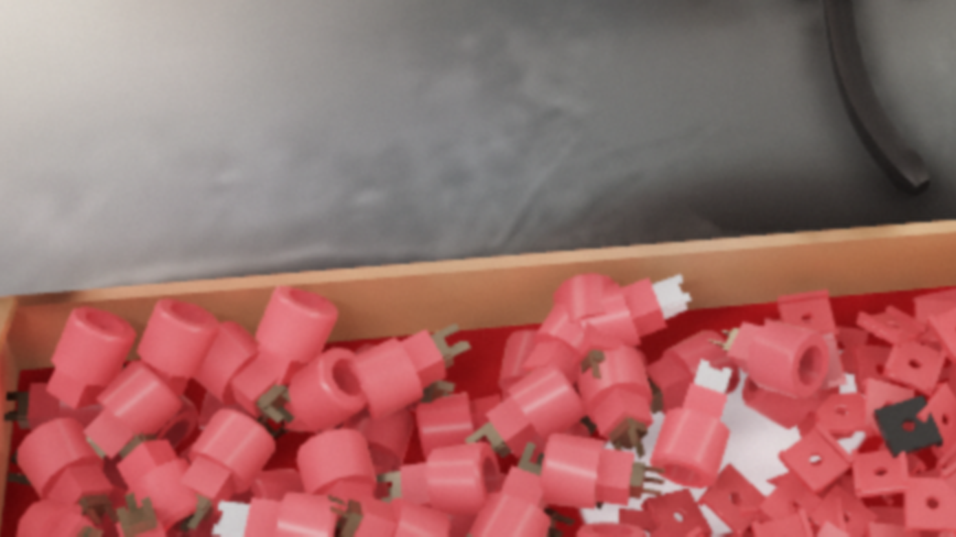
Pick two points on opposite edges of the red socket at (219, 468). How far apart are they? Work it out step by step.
Actual size ≈ 3.2 cm
Edge pixels: (179, 530), (253, 419)
Apparent size = √((253 - 179)² + (530 - 419)²) = 133 px
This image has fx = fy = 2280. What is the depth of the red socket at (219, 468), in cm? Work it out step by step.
Distance = focal length · actual size / apparent size = 2280 · 3.2 / 133 = 54.9 cm
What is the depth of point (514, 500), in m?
0.55
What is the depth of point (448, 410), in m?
0.58
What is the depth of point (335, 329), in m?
0.60
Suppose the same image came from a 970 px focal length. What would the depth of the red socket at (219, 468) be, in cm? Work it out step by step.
Distance = focal length · actual size / apparent size = 970 · 3.2 / 133 = 23.3 cm
